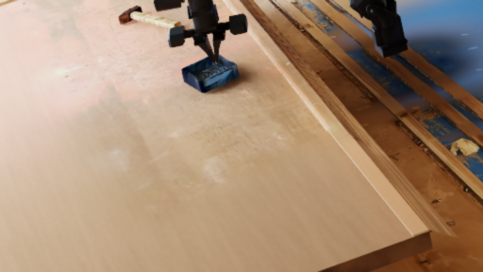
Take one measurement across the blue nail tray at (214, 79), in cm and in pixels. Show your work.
True size: about 12.5 cm
Opposite edges: (186, 83), (234, 62)
Size in pixels = sqrt((234 - 186)^2 + (83 - 62)^2) = 52 px
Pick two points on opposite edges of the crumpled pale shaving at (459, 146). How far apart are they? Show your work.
True size: about 6.2 cm
Opposite edges: (450, 149), (475, 143)
Size in pixels = sqrt((475 - 450)^2 + (149 - 143)^2) = 26 px
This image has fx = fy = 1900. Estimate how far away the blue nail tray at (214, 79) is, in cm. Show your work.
Depth = focal length * true size / size in pixels = 1900 * 12.5 / 52 = 456.7 cm
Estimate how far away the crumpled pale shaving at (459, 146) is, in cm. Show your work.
Depth = focal length * true size / size in pixels = 1900 * 6.2 / 26 = 453.1 cm
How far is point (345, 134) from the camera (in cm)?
410.3
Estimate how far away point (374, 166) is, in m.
3.949
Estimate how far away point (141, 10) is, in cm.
495.8
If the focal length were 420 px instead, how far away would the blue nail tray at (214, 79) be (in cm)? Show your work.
Depth = focal length * true size / size in pixels = 420 * 12.5 / 52 = 101.0 cm
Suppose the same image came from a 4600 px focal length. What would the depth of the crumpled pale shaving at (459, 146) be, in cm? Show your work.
Depth = focal length * true size / size in pixels = 4600 * 6.2 / 26 = 1096.9 cm
